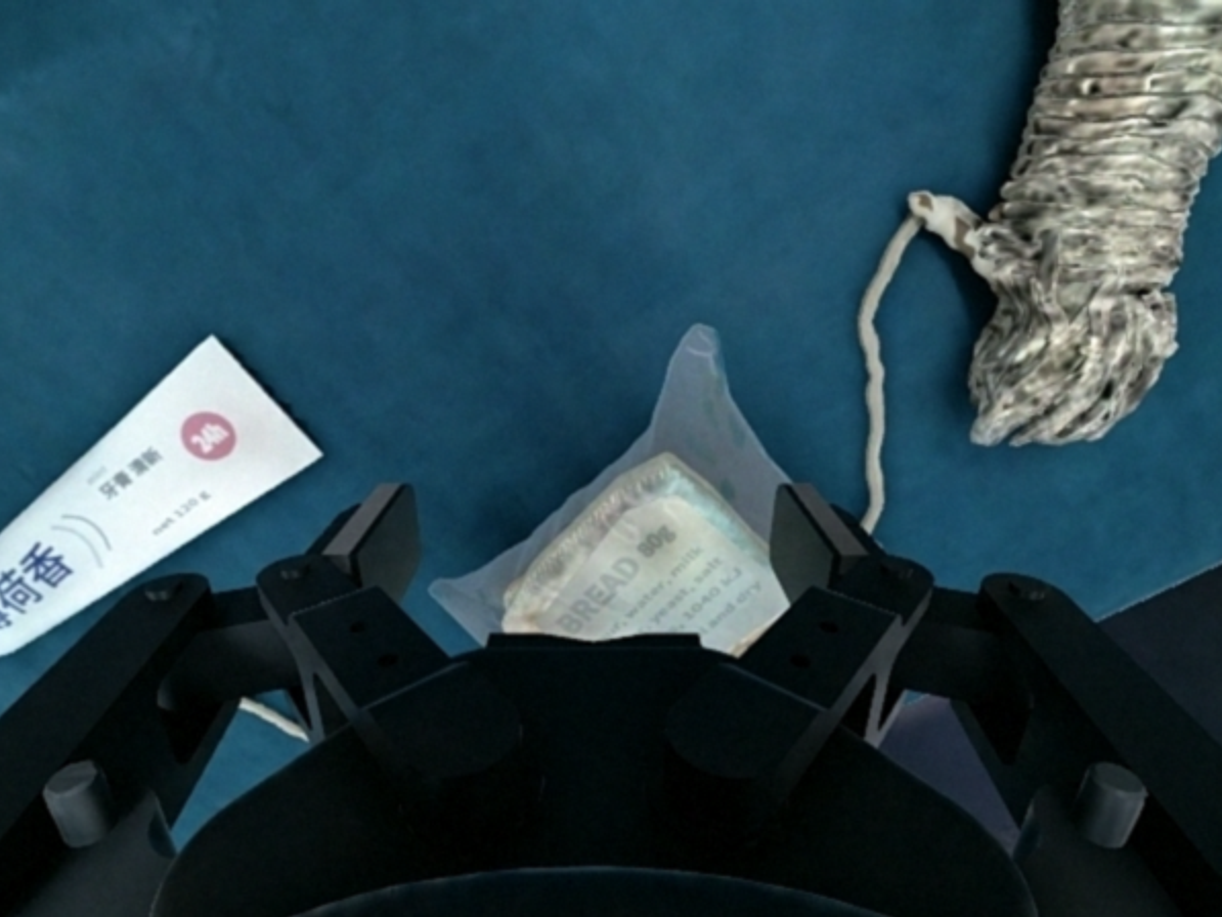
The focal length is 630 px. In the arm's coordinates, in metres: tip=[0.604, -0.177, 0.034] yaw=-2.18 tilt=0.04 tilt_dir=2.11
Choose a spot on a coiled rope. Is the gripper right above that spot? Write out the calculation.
Coiled rope: pixel (1157, 113)
Where the gripper would land: (599, 410)
Offset right in the image ≈ 0.135 m
Offset up in the image ≈ 0.088 m
Image right, in the arm's axes = (cos(yaw), sin(yaw)) = (cos(-2.18), sin(-2.18)) = (-0.572, -0.820)
Image up, in the arm's axes = (-sin(yaw), cos(yaw)) = (0.820, -0.572)
Move = offset right × image right + offset up × image up = 0.135 × (-0.572, -0.820) + 0.088 × (0.820, -0.572) = (-0.005, -0.161) m
Goal = tip + move = (0.604, -0.177) + (-0.005, -0.161) = (0.599, -0.338) m
Length of the move = √((-0.005)² + (-0.161)²) = 0.161 m
Lined up (within 0.02 m)? 0.161 ≥ 0.02, so no
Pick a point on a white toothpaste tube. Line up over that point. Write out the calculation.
White toothpaste tube: pixel (189, 473)
Where the gripper would land: (599, 410)
Offset right in the image ≈ -0.147 m
Offset up in the image ≈ -0.018 m
Image right, in the arm's axes = (cos(yaw), sin(yaw)) = (cos(-2.18), sin(-2.18)) = (-0.572, -0.820)
Image up, in the arm's axes = (-sin(yaw), cos(yaw)) = (0.820, -0.572)
Move = offset right × image right + offset up × image up = -0.147 × (-0.572, -0.820) + (-0.018) × (0.820, -0.572) = (0.069, 0.131) m
Goal = tip + move = (0.604, -0.177) + (0.069, 0.131) = (0.673, -0.046) m
Length of the move = √(0.069² + 0.131²) = 0.148 m
Lined up to begin with (within 0.02 m)? 0.148 ≥ 0.02, so no
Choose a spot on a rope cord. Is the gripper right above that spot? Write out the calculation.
Rope cord: pixel (875, 287)
Where the gripper would land: (599, 410)
Offset right in the image ≈ 0.089 m
Offset up in the image ≈ 0.044 m
Image right, in the arm's axes = (cos(yaw), sin(yaw)) = (cos(-2.18), sin(-2.18)) = (-0.572, -0.820)
Image up, in the arm's axes = (-sin(yaw), cos(yaw)) = (0.820, -0.572)
Move = offset right × image right + offset up × image up = 0.089 × (-0.572, -0.820) + 0.044 × (0.820, -0.572) = (-0.015, -0.098) m
Goal = tip + move = (0.604, -0.177) + (-0.015, -0.098) = (0.589, -0.275) m
Length of the move = √((-0.015)² + (-0.098)²) = 0.099 m
Lined up (within 0.02 m)? 0.099 ≥ 0.02, so no
